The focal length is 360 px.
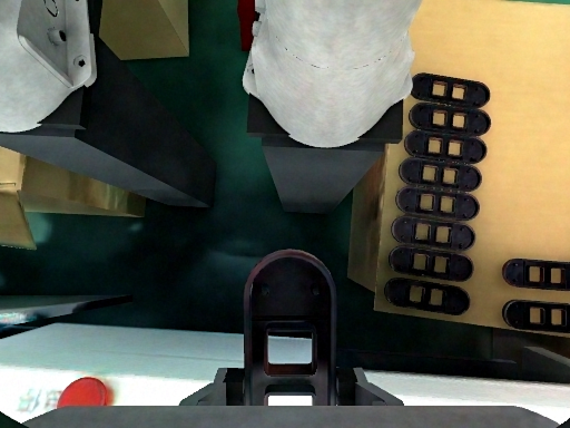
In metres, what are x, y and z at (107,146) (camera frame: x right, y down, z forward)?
(-0.244, -0.092, 0.494)

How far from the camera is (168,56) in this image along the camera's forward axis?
45.85 inches

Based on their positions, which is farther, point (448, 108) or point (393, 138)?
point (448, 108)

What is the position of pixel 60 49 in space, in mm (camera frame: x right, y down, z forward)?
(-247, -181, 397)

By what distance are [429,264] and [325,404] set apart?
0.471m

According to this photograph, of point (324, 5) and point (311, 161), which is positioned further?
point (311, 161)

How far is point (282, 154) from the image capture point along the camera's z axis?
17.45 inches

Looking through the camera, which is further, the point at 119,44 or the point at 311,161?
the point at 119,44

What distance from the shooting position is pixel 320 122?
35.2cm

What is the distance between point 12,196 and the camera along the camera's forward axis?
0.606 metres

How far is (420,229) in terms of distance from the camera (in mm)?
621

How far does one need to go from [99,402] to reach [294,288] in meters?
0.234

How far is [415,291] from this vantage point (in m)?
0.610

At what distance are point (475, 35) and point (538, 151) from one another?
23.6cm

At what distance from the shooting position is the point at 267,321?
19.3cm

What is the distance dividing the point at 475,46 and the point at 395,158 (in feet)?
0.834

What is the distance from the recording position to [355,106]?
12.93 inches
